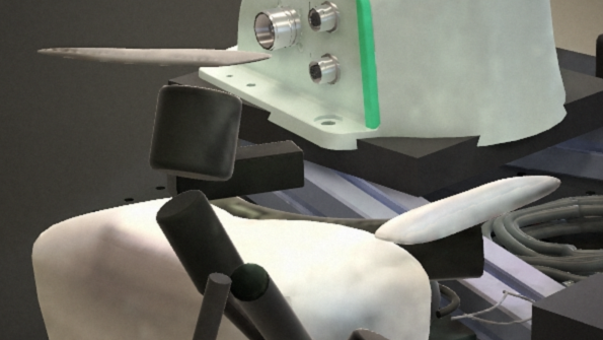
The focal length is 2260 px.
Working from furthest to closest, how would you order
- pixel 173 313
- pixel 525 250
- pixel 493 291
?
pixel 525 250 > pixel 493 291 > pixel 173 313

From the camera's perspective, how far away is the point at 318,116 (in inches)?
49.29

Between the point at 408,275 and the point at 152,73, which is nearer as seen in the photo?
the point at 408,275

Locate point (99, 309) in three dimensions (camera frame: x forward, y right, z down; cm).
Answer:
(103.1, -9.2, 6.3)

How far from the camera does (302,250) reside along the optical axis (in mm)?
997

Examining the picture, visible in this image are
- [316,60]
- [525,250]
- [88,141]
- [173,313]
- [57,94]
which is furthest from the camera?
[57,94]

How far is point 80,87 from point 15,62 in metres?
0.083

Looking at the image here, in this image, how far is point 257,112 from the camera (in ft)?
4.205

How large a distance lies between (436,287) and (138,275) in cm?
15.0

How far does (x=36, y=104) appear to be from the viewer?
5.065 feet

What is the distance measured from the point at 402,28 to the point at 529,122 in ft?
0.295

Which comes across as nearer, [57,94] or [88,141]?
[88,141]

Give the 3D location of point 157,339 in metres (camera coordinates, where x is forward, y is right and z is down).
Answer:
(1.006, -0.064, 0.075)

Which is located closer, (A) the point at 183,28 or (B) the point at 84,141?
(B) the point at 84,141

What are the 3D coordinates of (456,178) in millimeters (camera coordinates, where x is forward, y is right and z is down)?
(1221, 84, 4)

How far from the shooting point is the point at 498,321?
106.9cm

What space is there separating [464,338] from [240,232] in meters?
0.131

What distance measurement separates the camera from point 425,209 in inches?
39.22

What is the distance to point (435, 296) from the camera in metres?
1.068

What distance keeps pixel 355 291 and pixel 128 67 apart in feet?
2.155

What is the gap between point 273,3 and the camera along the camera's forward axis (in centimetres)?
129.2

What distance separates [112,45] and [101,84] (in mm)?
95

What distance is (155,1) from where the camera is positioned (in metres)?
1.777
